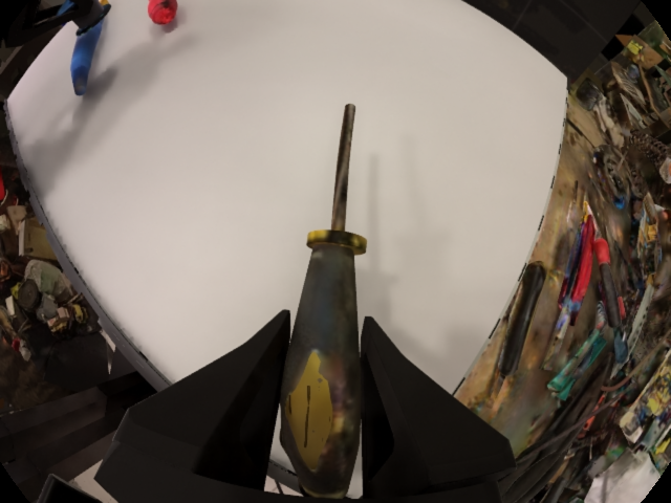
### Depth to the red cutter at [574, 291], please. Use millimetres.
197 mm

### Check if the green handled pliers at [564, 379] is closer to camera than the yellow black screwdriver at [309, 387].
no

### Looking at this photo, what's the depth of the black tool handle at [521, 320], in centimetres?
18.9 cm

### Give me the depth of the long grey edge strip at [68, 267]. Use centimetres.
14.8 cm

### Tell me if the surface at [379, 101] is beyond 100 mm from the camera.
yes

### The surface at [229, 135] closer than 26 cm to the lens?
yes

